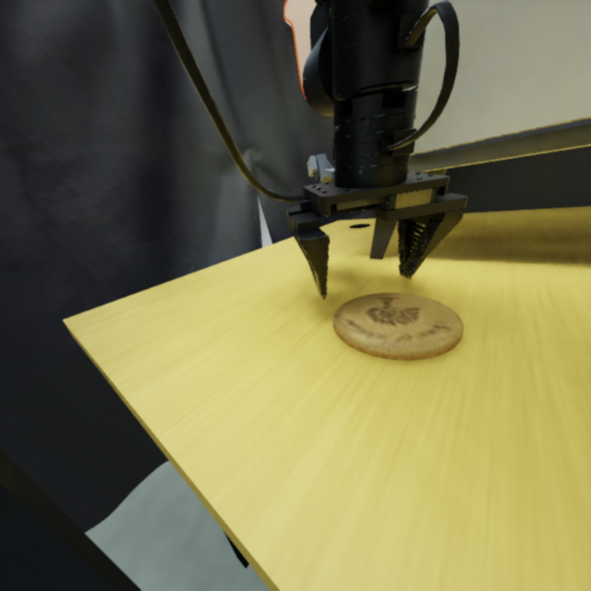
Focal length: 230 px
range to the spot at (16, 550): 15.2 cm
less depth (the round cork coaster located at (403, 331) vs the spot at (429, 55)): the round cork coaster located at (403, 331)
depth reading for the spot at (413, 207): 17.9 cm
